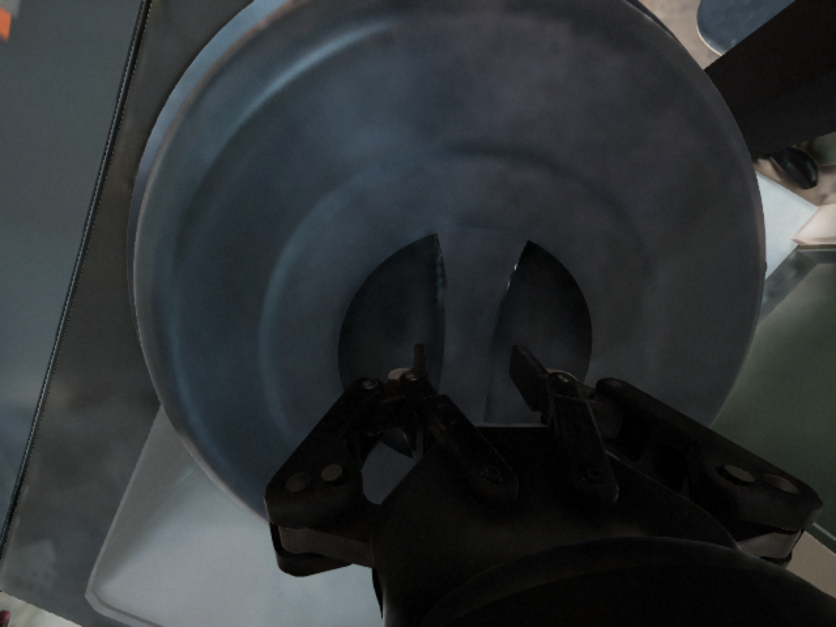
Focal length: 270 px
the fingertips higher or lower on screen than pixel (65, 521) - higher
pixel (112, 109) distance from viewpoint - 171 mm
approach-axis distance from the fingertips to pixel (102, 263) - 45 mm
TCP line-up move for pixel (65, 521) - left: 363 mm; down: 189 mm
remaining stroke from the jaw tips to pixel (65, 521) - 33 mm
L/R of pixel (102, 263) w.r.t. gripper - left
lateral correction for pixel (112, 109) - left
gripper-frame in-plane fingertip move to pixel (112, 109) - left: 223 mm; up: 148 mm
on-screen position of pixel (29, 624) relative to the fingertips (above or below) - below
